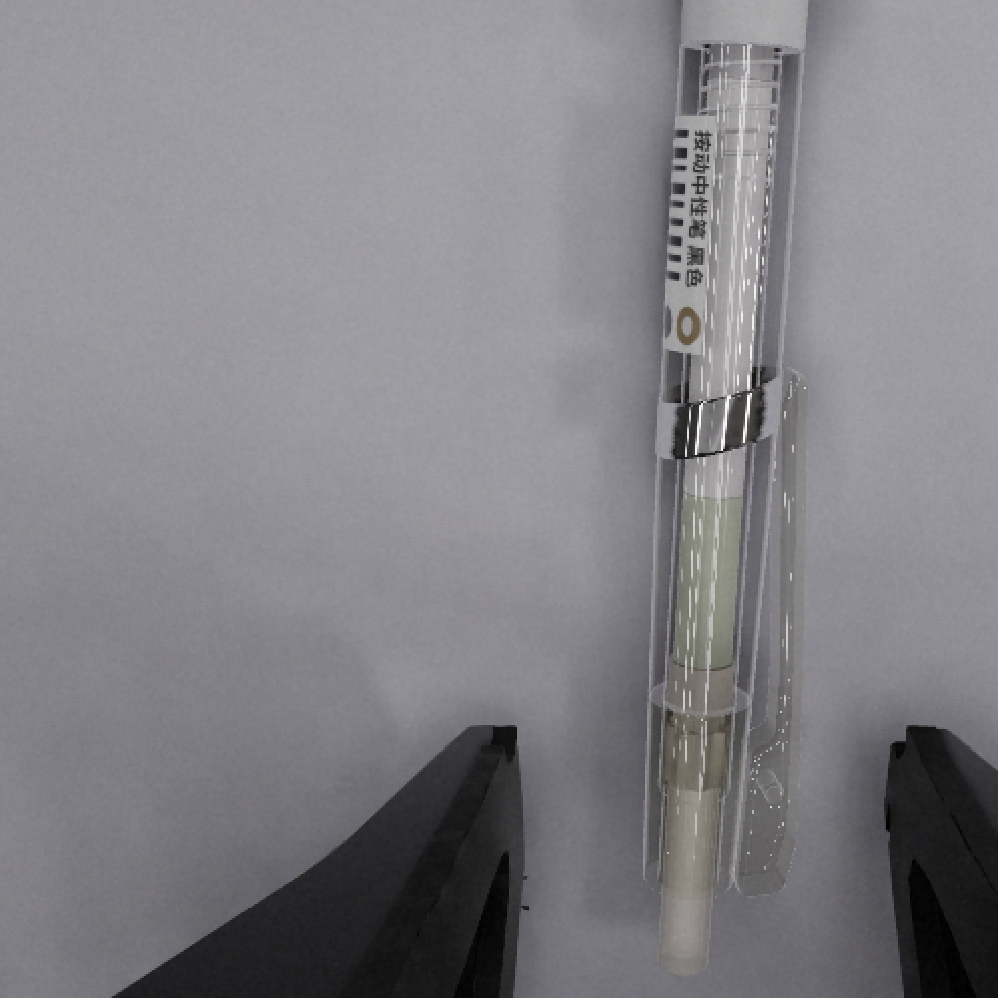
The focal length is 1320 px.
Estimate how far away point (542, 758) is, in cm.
14.1
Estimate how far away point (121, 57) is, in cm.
12.8
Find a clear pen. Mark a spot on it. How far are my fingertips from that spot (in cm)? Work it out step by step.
Where the fingertips would meet: pixel (706, 774), depth ≈ 12.8 cm
Clear pen: pixel (708, 558), depth ≈ 12.5 cm
Forward = object depth − fingertip depth = 12.5 − 12.8 = -0.3 cm
Right of the fingertips ≈ 0.0 cm
Down from the fingertips ≈ -2.1 cm
Straight-line distance = √(forward² + right² + down²) = √((-0.3)² + 0.0² + (-2.1)²) = 2.1 cm
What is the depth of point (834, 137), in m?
0.129
